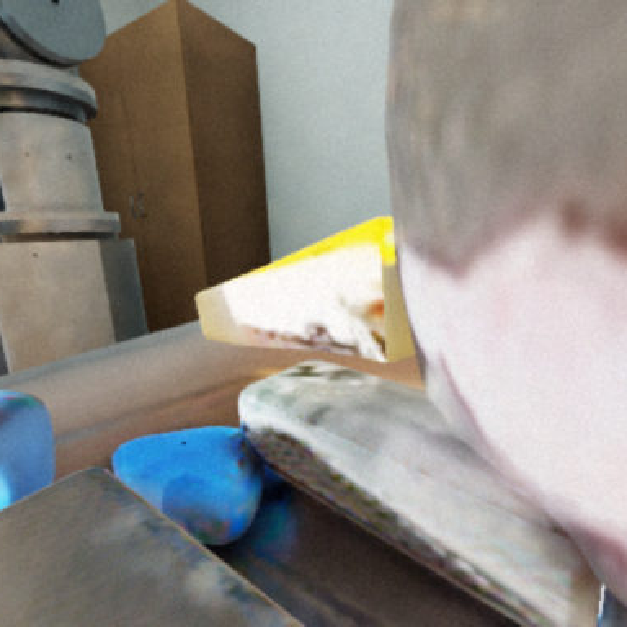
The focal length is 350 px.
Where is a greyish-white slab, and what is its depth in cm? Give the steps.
Location: (382, 459)
Edge pixels: (395, 548), (462, 440)
Size in pixels = sqrt((462 - 395)^2 + (548 - 440)^2) = 127 px
Actual size ≈ 2.4 cm
Distance = focal length * actual size / size in pixels = 350 * 2.4 / 127 = 6.6 cm
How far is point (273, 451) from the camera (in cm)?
8.8
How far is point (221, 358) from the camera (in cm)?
19.9
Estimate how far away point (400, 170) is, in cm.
6.7
